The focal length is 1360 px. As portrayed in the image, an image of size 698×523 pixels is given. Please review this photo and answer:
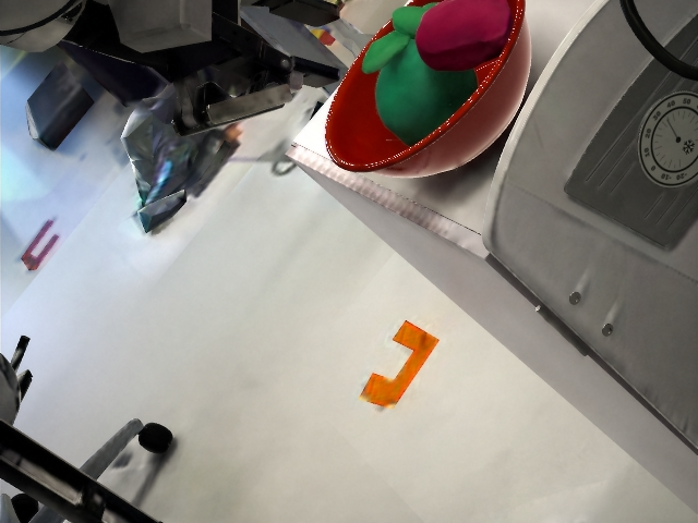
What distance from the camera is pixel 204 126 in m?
0.696

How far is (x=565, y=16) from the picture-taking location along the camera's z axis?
2.823ft

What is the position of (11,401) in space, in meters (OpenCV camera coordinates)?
(-0.508, 0.211, 2.042)

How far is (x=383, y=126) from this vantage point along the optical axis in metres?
0.897

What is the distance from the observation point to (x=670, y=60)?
499mm

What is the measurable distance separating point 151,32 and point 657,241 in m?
0.352

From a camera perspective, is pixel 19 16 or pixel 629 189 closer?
pixel 19 16

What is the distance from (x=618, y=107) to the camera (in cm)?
76.1

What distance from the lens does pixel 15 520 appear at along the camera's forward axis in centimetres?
250.9

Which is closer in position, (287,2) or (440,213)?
(287,2)

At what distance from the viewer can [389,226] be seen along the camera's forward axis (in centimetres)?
95.0

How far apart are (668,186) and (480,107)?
4.71 inches

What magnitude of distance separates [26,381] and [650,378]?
60.81 inches

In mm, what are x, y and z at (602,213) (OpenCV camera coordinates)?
(145, -28, 777)

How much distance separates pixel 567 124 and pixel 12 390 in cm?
147.1

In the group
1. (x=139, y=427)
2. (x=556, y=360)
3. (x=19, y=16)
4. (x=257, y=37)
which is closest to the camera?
(x=19, y=16)

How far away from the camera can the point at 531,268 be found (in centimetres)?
76.7
